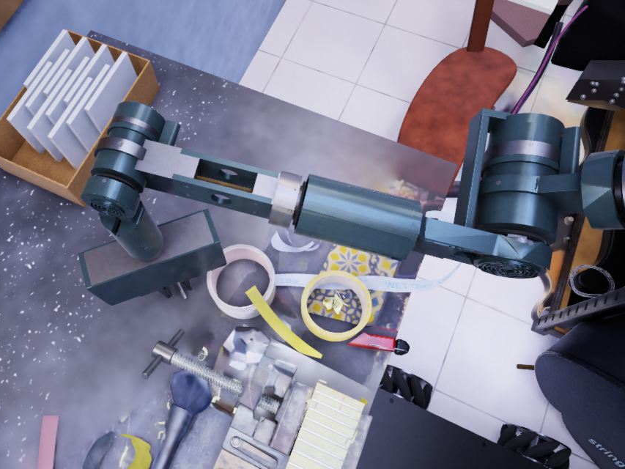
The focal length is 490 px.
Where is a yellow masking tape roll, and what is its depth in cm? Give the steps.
Pixel: (349, 278)
Edge pixels: (310, 280), (360, 330)
Apparent size = √((360 - 310)² + (330 - 280)²) = 71 px
Real size ≈ 8.8 cm
Depth = focal length · real size / apparent size = 490 · 8.8 / 71 = 60.7 cm
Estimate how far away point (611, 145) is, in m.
1.514
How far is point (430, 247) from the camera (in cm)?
40.8
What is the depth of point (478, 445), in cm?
111.0
